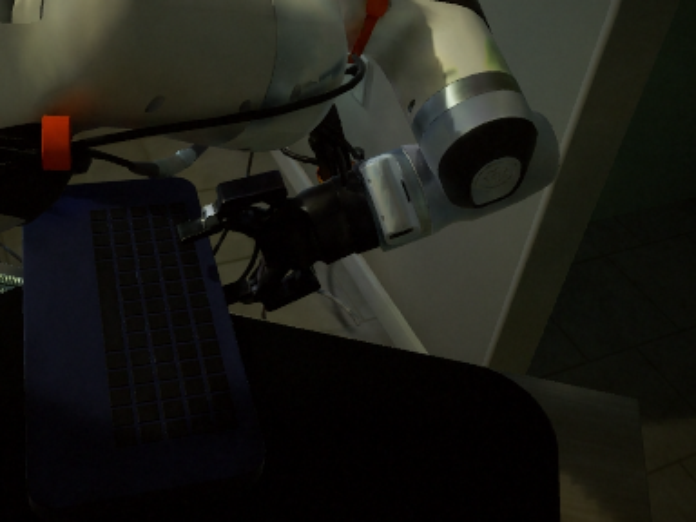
What distance is there between the keyboard near [160, 419] and the surface at [305, 466], in inches? -> Approximately 4.6 inches
Which is nearer to the camera, would you say: the surface at [457, 160] or the surface at [361, 272]? -> The surface at [457, 160]
i need the depth for the keyboard near [160, 419]
(in inches) -> Approximately 24.5 inches
I want to know how far the surface at [305, 466] is from the camera. (in inches) -> Approximately 25.0 inches
